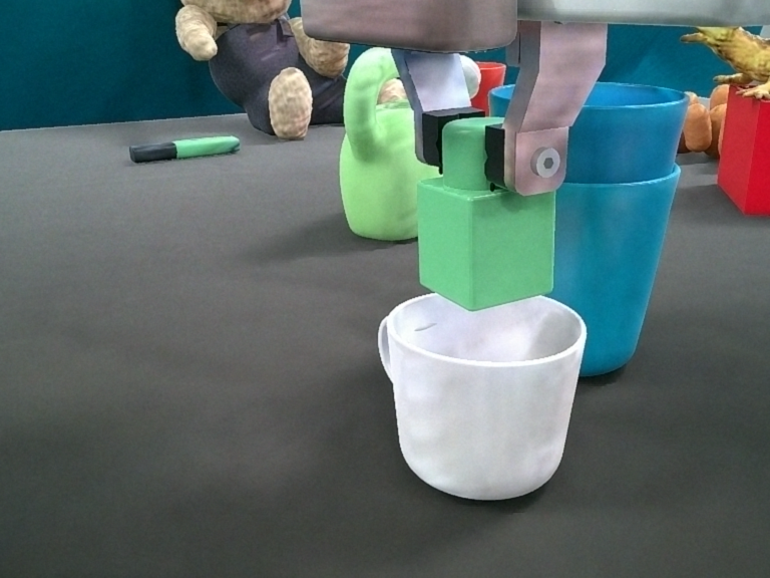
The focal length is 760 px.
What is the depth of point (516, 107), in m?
0.198
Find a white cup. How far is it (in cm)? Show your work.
Location: (501, 440)
Edges: (394, 395), (573, 398)
Size in the image = sqrt((573 - 394)^2 + (398 - 395)^2) = 179 px
Physical size: about 5.6 cm
Depth = focal length * physical size / size in the image = 760 * 5.6 / 179 = 23.8 cm
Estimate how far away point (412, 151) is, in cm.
47.5
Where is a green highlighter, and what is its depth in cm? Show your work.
Location: (211, 148)
Edges: (176, 150), (239, 143)
Size in the image = sqrt((239 - 176)^2 + (150 - 143)^2) = 63 px
Physical size: about 6.4 cm
Depth = focal length * physical size / size in the image = 760 * 6.4 / 63 = 77.2 cm
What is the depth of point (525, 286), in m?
0.233
